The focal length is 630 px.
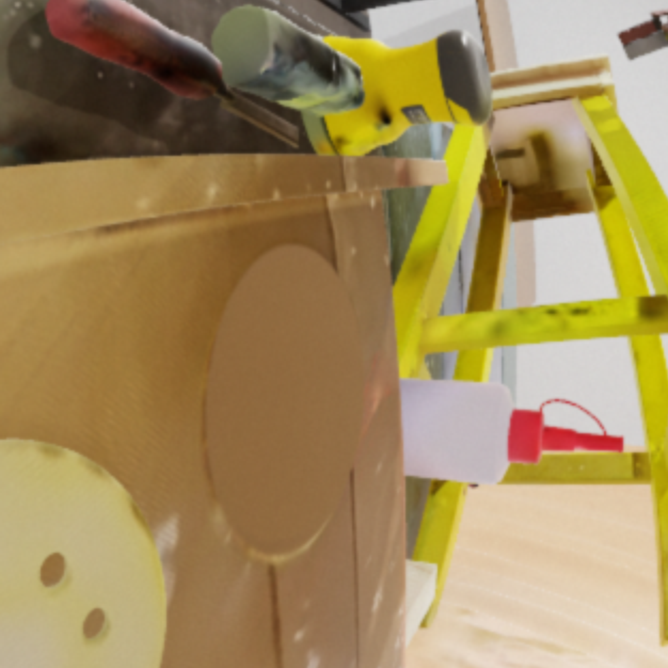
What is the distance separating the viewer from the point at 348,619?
30.5cm

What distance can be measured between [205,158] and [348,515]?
185 millimetres

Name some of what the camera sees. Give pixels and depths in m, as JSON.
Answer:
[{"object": "chisel", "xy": [161, 60], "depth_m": 0.310}, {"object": "yellow wooden stool", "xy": [541, 126], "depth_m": 0.957}, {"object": "white glue bottle", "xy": [464, 419], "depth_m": 0.354}]

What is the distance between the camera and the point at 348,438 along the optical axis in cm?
29.4

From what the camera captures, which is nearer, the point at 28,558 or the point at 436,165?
the point at 28,558

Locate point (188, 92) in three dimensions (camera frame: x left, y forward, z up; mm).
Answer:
(78, 343, 141)

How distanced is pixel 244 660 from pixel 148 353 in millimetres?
129

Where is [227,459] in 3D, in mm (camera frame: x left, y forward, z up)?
(35, 205, -42)

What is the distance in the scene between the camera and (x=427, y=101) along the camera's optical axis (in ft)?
1.568

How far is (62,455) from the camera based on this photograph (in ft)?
0.442

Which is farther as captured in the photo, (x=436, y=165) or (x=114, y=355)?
(x=436, y=165)

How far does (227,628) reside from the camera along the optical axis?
206 mm

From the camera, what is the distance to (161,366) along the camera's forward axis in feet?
0.575

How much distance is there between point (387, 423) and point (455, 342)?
0.930ft

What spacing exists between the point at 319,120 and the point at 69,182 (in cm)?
39.7

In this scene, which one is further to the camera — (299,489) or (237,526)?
(299,489)

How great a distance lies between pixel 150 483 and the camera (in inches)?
6.71

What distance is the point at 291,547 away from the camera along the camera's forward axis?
24.6 centimetres
